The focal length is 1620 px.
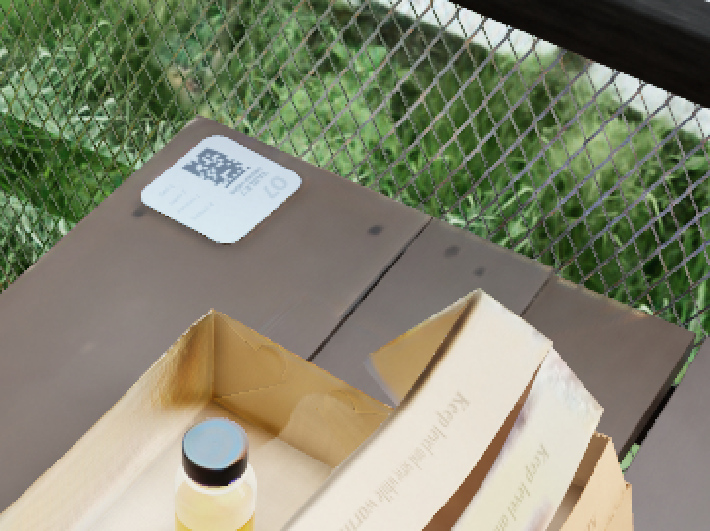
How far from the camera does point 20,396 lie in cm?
86.7

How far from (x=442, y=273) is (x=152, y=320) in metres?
0.171

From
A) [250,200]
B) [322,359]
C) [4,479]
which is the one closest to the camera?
[4,479]

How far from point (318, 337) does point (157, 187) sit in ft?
0.509

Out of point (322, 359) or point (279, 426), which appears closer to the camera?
point (279, 426)

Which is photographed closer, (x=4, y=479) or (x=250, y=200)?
(x=4, y=479)

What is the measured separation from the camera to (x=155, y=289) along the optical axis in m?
0.928

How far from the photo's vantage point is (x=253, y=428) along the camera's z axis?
841 millimetres

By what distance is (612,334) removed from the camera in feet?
3.019

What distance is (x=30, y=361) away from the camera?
2.903 feet

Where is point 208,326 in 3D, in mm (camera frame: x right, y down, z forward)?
(-75, 31, 833)

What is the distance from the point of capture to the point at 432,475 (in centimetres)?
63.0

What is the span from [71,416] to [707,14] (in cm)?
41.9

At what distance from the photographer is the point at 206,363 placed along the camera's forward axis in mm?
838

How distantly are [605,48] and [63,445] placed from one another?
0.387 metres

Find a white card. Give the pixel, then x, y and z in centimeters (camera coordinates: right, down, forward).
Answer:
(204, 183), at (-9.1, -5.0, 99.0)

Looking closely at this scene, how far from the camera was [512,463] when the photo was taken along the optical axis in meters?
0.650

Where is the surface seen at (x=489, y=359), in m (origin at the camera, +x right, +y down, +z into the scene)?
(0.055, 0.038, 0.663)
